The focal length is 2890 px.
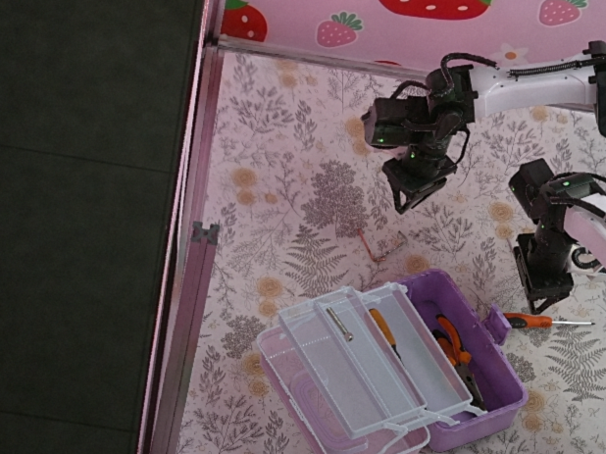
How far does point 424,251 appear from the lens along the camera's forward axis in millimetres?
4414

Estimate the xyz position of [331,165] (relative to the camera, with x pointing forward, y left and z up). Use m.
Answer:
(4.495, -0.045, 0.096)

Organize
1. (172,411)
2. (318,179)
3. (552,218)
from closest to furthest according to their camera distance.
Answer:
(172,411) < (552,218) < (318,179)

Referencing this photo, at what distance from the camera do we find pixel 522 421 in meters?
4.240

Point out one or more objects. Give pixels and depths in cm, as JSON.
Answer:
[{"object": "orange pliers", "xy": [455, 338], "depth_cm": 426.6}, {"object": "purple clear tool box", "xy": [377, 406], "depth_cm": 407.1}]

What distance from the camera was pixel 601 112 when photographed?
13.682 feet

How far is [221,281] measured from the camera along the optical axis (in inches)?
169.98

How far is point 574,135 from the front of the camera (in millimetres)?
4611

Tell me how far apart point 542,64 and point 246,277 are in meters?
0.554

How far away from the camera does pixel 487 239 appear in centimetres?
444.8

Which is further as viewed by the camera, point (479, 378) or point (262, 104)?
point (262, 104)

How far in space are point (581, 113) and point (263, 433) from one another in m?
0.853

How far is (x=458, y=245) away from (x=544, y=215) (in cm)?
35.1

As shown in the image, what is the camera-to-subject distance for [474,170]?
453.4 centimetres

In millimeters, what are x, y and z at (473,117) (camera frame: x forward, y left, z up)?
(4173, -246, 159)

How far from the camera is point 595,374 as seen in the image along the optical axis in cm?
431.5

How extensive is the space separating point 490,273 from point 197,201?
18.22 inches

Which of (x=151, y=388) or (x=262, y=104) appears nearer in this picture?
(x=151, y=388)
